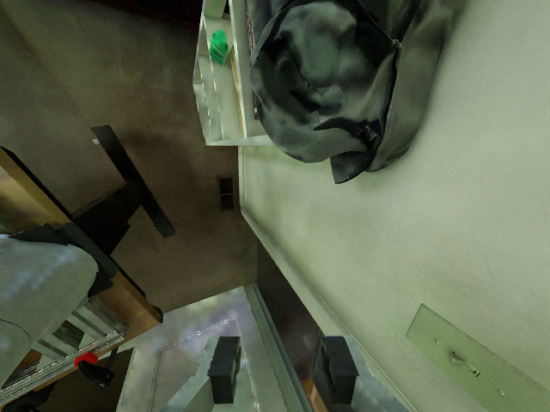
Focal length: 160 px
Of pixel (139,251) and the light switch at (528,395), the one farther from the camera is pixel (139,251).
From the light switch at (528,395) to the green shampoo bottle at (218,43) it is 73.3 cm.
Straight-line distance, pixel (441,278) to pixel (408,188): 13.8 cm.
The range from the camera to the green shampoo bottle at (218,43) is 37.2 cm.
